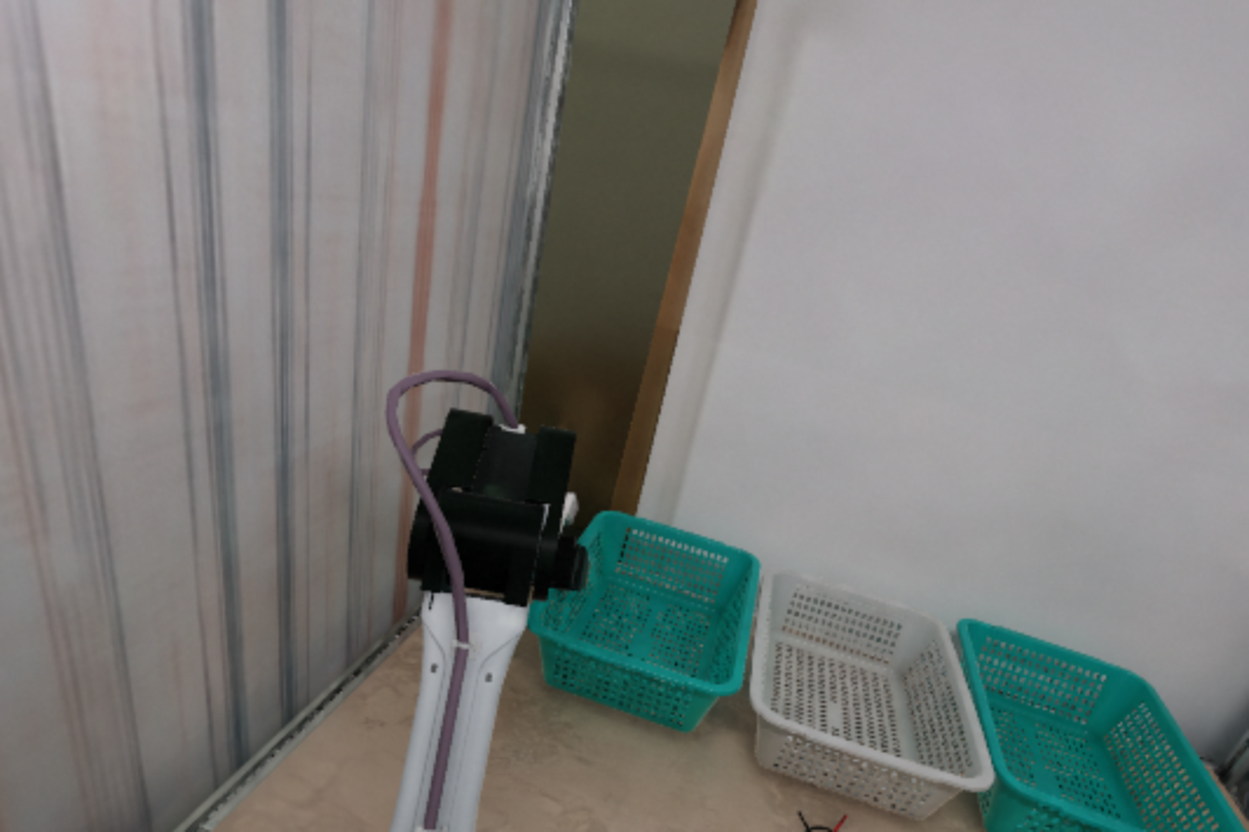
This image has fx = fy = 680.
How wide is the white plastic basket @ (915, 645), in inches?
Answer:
Around 10.6 in, I'd say.
